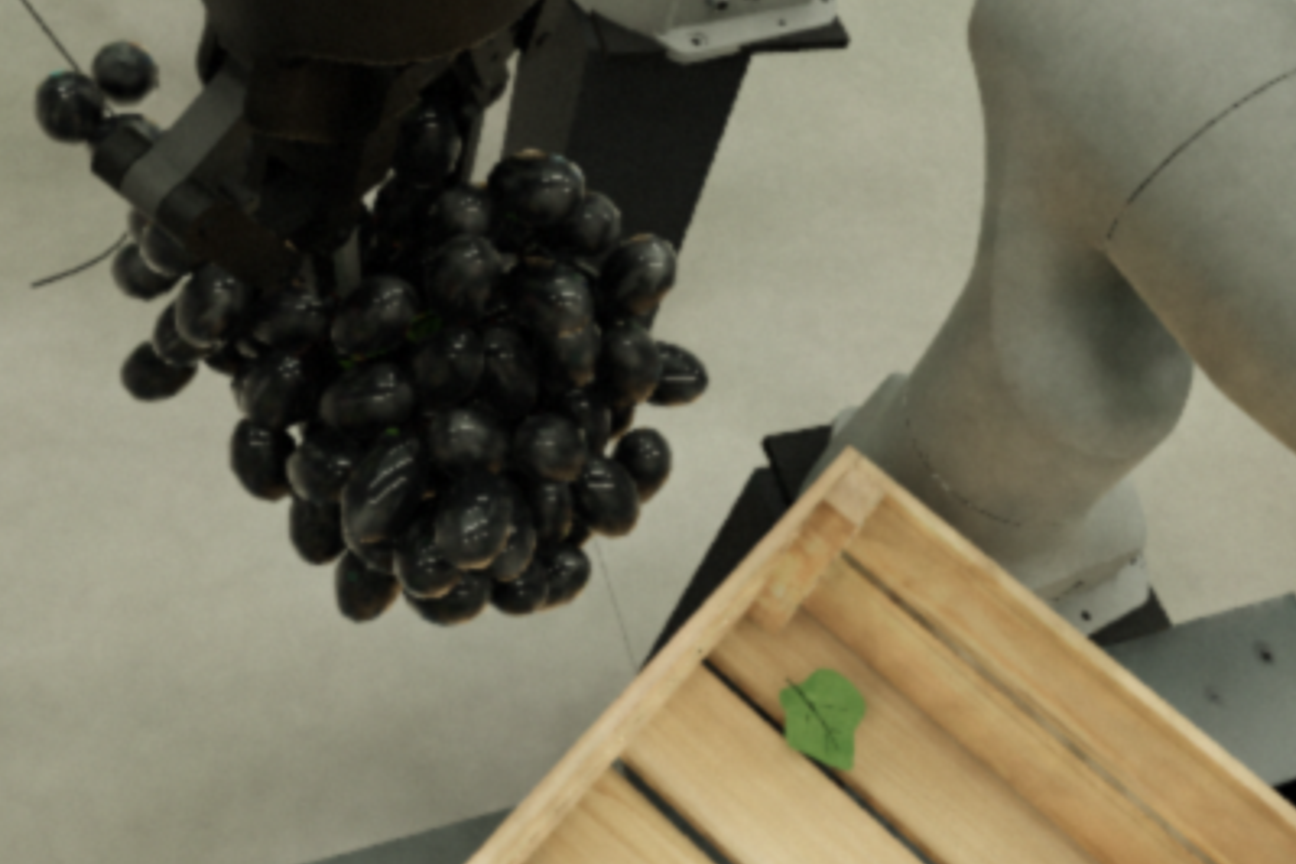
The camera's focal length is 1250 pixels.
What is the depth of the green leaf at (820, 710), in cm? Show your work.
Physical size ≈ 4.7 cm
Edges: (810, 756), (830, 669)
Size in pixels = sqrt((830 - 810)^2 + (756 - 669)^2) = 89 px
Depth = focal length * physical size / size in pixels = 1250 * 4.7 / 89 = 66.0 cm
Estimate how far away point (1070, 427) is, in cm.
53.3
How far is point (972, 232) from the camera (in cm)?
159.2
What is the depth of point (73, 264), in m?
1.274
